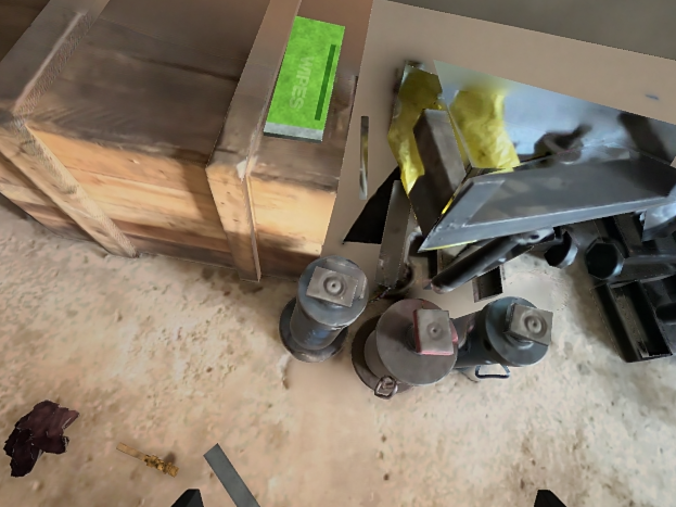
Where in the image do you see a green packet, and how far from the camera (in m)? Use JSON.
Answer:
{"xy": [305, 88], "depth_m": 0.503}

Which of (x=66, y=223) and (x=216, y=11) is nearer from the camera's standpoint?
(x=216, y=11)

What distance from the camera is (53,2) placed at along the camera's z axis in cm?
48.5

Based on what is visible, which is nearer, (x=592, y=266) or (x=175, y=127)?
(x=175, y=127)

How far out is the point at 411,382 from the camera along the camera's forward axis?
1.739 feet

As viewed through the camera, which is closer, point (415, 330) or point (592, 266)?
point (415, 330)

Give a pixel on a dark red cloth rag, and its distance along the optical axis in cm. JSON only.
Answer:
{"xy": [50, 416], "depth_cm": 63.7}

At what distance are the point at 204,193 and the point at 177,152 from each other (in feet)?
0.253

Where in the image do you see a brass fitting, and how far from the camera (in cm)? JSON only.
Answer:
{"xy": [168, 468], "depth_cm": 65.1}

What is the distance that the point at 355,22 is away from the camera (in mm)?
581

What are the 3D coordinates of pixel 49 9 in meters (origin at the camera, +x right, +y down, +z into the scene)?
(-0.363, -0.309, 0.480)

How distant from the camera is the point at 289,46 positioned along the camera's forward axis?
0.528 metres

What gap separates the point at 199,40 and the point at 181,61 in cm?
4.6

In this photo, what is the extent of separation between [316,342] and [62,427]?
0.420 meters

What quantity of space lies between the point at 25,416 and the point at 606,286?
117.3 centimetres

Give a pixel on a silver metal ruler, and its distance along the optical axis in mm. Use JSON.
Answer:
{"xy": [238, 493], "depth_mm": 659}

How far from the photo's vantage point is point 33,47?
17.93 inches

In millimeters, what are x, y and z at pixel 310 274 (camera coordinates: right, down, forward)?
(-41, 32, 591)

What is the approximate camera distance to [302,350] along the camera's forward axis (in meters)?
0.746

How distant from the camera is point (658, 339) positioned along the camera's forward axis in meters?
0.831

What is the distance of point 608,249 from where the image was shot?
874mm
